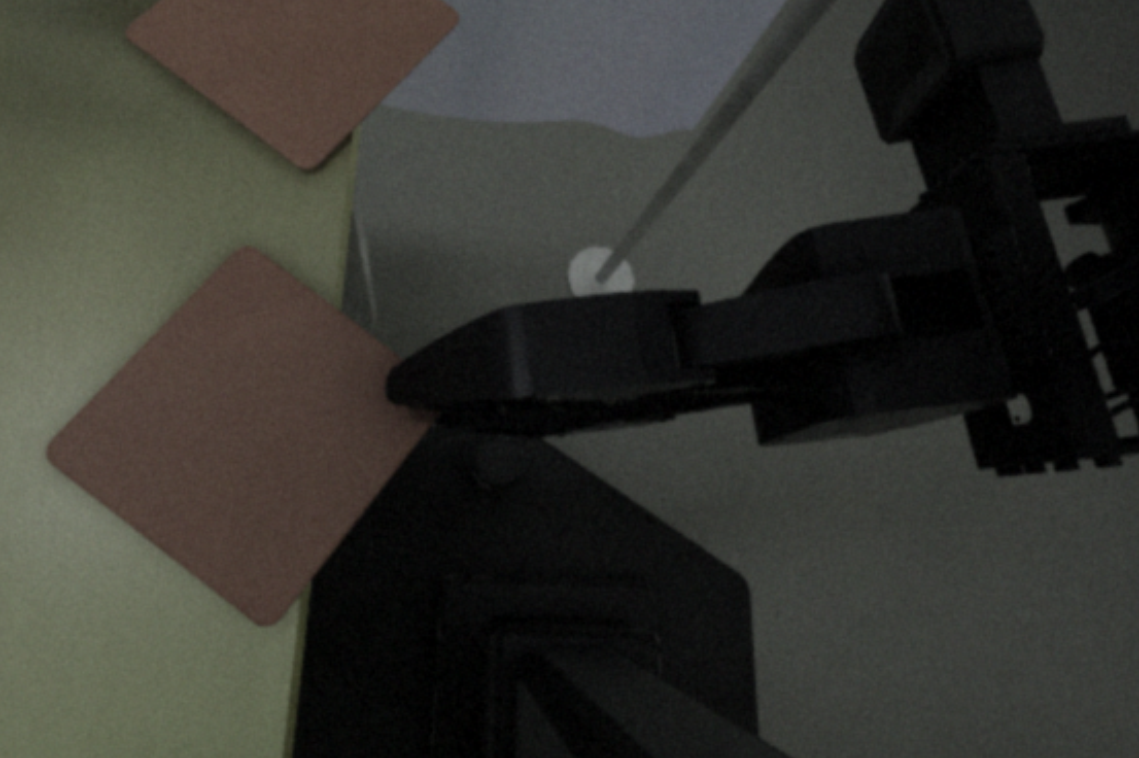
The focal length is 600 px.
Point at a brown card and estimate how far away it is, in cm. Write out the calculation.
Pixel: (299, 431)
Edges: (154, 544), (338, 309)
Size in the image = sqrt((338 - 154)**2 + (544 - 309)**2) = 298 px
Real size ~ 9.9 cm
Distance from the camera = focal length * real size / size in the image = 600 * 9.9 / 298 = 19.9 cm
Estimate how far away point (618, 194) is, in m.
1.109
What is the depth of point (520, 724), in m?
0.486
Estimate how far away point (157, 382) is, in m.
0.207
